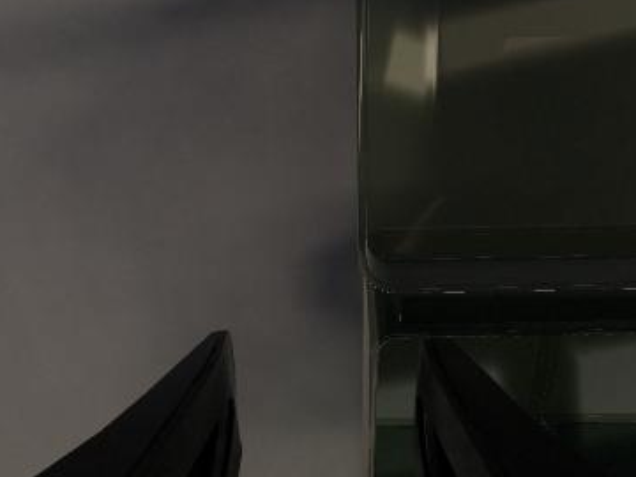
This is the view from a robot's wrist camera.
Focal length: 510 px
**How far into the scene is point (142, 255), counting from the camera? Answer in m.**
Around 0.127 m.

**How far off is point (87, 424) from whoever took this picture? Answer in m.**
Around 0.156 m.

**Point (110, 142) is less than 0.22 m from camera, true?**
Yes.

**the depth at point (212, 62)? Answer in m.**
Around 0.103 m.

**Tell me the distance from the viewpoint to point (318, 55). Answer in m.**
Around 0.101 m.

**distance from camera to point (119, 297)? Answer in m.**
Around 0.133 m.

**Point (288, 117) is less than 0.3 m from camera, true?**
Yes.

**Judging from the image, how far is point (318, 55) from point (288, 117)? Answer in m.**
Around 0.015 m.

